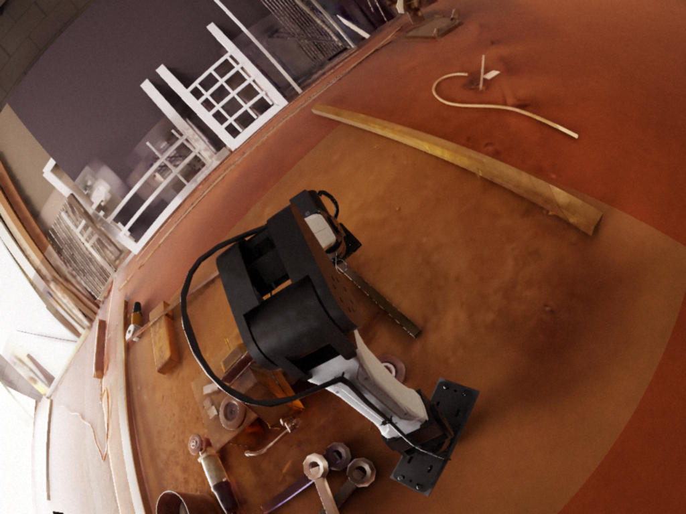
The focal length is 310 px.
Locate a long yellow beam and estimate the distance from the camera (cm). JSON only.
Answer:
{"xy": [583, 212], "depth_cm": 60.4}

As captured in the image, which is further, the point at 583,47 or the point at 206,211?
the point at 206,211

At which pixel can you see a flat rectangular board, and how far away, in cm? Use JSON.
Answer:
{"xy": [221, 436], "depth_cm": 66.9}

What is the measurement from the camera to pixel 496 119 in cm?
98.5

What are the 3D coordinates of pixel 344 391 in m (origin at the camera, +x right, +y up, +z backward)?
(0.002, -0.133, -0.282)

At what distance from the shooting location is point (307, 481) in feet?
1.975

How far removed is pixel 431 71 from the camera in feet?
4.633

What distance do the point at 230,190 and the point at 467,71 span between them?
149.8 cm

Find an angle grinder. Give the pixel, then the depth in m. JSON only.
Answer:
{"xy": [208, 454], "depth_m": 0.722}

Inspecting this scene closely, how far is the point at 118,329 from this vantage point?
148.6cm

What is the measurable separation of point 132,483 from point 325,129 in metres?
1.933

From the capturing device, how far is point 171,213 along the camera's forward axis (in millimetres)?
2116

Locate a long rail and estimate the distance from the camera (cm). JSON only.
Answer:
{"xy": [126, 423], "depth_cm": 98.2}

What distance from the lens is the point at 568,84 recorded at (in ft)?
2.938

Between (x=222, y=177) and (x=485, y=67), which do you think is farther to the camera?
(x=222, y=177)

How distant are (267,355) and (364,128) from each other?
4.323 ft

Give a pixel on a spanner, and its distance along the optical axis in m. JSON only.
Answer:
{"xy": [321, 472], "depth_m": 0.583}

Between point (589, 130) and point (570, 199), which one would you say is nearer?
point (570, 199)

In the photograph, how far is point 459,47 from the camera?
1.460 m

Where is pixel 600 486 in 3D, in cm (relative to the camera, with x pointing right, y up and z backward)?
(50.2, -44.8, -31.9)

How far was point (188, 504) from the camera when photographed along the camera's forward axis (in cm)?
57.3

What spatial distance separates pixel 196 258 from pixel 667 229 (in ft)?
6.256
